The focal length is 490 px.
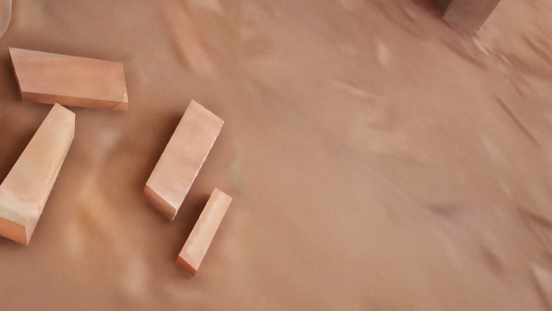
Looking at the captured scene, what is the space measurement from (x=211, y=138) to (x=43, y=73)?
0.196ft

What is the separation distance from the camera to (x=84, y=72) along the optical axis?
0.555ft

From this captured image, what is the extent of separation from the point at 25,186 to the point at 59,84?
46 millimetres

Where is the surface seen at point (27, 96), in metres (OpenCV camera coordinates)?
(-0.081, -0.019, 0.158)

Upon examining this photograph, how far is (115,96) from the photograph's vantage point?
0.168 meters

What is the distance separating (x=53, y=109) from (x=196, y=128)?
0.149 feet

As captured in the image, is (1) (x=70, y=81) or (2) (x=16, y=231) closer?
(2) (x=16, y=231)

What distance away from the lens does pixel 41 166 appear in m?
0.135

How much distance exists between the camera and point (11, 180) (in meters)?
0.129

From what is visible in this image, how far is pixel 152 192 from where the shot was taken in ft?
0.489

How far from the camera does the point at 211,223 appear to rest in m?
0.152

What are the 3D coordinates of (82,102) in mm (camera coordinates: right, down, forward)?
(-66, -18, 165)

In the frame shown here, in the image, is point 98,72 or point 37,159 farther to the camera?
point 98,72

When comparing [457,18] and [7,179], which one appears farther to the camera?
[457,18]

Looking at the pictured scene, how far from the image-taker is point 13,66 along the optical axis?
0.528 ft

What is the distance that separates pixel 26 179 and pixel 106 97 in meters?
0.045

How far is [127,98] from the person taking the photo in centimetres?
16.9
